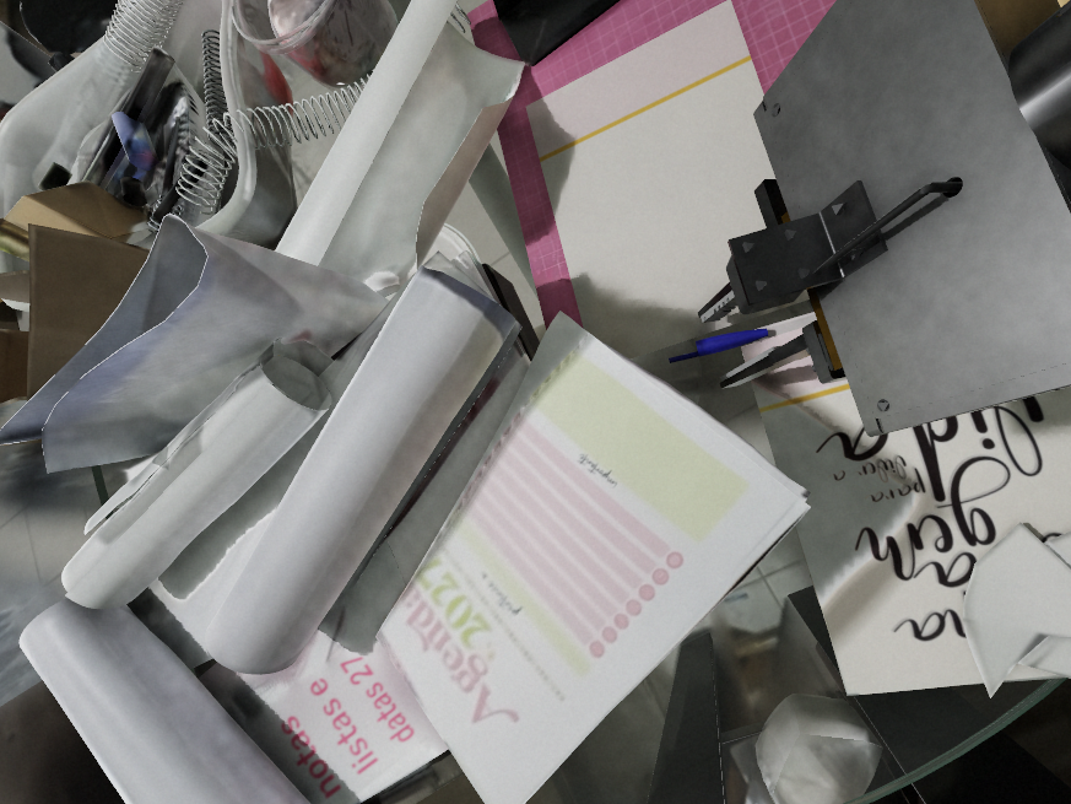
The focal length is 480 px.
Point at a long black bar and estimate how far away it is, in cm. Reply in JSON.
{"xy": [552, 14], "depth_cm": 35.1}
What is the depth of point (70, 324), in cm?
31.3
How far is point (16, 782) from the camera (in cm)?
93.6
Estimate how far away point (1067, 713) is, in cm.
67.6
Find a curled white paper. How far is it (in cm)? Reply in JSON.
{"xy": [400, 216], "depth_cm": 37.7}
